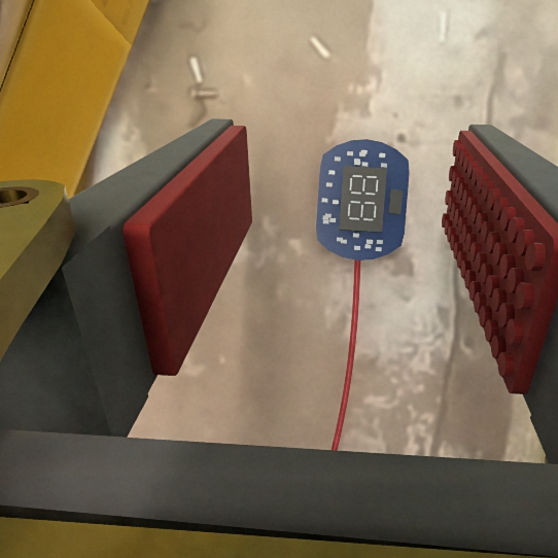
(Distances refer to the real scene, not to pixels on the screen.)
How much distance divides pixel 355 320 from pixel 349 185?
35 millimetres

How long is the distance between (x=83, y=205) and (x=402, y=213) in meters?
0.09

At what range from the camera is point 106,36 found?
0.12m

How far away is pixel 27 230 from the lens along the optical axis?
0.04 meters

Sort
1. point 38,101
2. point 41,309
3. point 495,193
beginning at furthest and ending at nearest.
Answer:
point 38,101 → point 495,193 → point 41,309

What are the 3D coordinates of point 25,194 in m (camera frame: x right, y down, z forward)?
(-0.024, -0.008, 0.048)

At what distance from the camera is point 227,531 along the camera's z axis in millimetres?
23

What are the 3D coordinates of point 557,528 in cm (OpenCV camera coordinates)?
(1.3, 1.2, 2.1)

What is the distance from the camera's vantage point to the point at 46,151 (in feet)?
0.38

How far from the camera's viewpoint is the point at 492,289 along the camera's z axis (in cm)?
6.6

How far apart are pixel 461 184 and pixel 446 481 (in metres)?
0.08

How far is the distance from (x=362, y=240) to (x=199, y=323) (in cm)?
6.4

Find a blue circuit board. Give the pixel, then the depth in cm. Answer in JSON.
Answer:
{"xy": [372, 208], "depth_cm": 12.4}

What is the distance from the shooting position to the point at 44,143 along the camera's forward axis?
0.12 metres

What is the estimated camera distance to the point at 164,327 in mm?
61

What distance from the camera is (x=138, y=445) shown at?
2.6 centimetres

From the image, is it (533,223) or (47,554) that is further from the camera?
(533,223)
